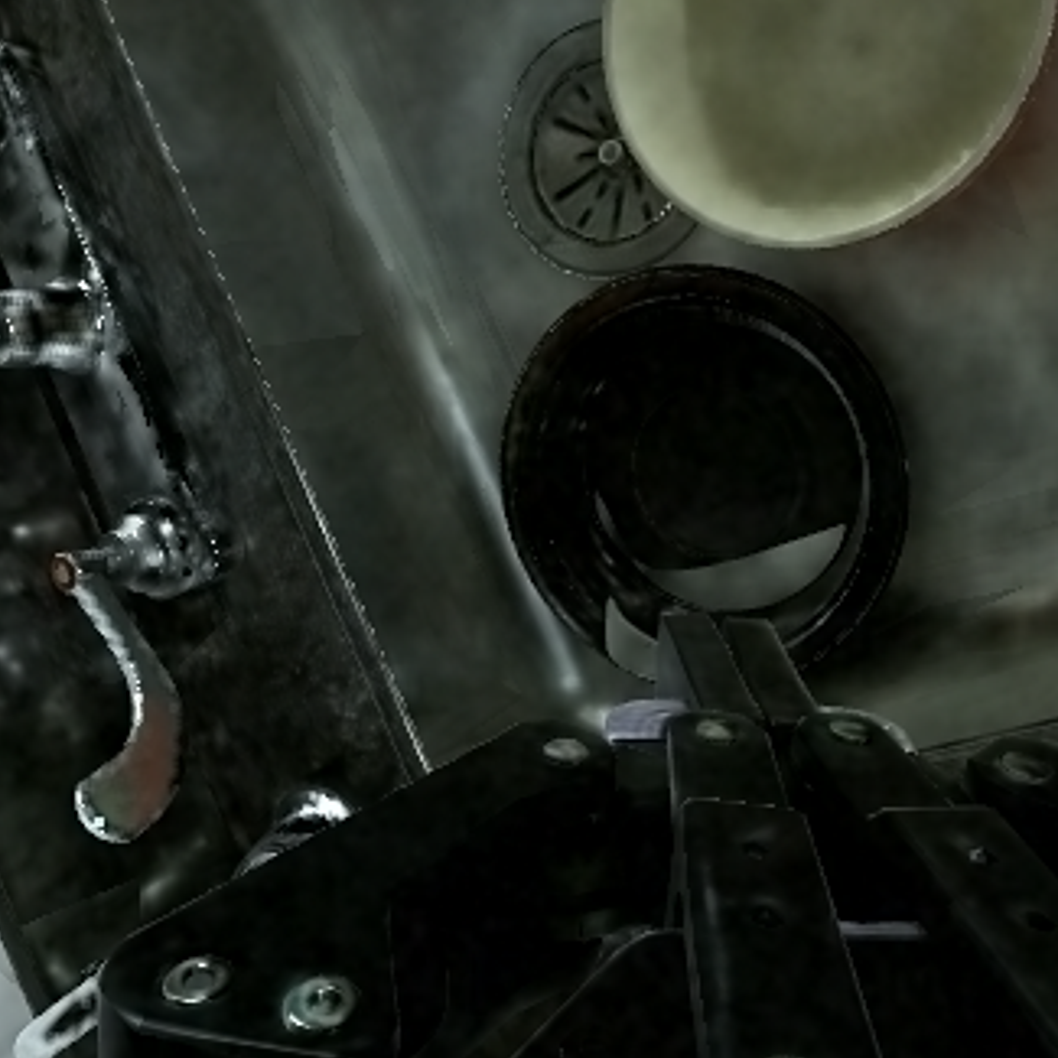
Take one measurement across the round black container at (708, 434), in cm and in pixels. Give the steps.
Real size: about 18.2 cm
Opposite edges: (498, 459), (907, 474)
Size in pixels = sqrt((907 - 498)^2 + (474 - 459)^2) = 409 px
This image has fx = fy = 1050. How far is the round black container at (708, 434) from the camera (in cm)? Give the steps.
Depth = focal length * real size / size in pixels = 1050 * 18.2 / 409 = 46.7 cm
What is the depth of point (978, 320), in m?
0.422
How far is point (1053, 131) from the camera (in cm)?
39.6
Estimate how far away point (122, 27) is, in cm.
44.4
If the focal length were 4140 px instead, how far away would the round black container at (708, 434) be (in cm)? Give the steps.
Depth = focal length * real size / size in pixels = 4140 * 18.2 / 409 = 184.2 cm
